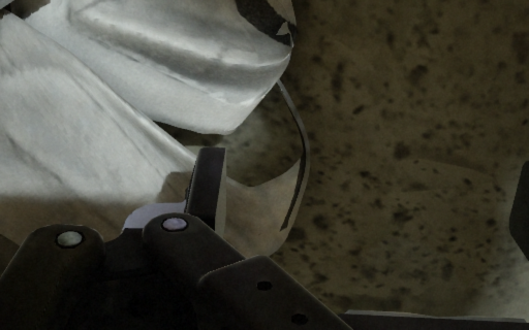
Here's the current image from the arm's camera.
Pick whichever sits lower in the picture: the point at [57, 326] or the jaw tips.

The point at [57, 326] is lower in the picture.

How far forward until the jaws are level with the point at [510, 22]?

7.0 cm from the fingertips.

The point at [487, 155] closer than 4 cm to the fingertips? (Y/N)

N

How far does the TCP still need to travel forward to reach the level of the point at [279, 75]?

Something like 4.2 cm.

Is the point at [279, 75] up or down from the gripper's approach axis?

The gripper should go up.

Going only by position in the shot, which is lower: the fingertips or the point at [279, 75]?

In the shot, the fingertips appear lower than the point at [279, 75].

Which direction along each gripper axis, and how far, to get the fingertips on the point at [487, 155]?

You'd move 6.0 cm to the right, 2.7 cm down and 7.1 cm forward.

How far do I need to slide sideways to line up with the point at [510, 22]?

Best guess: 6.0 cm to the right.

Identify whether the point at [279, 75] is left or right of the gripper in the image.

My answer: left.

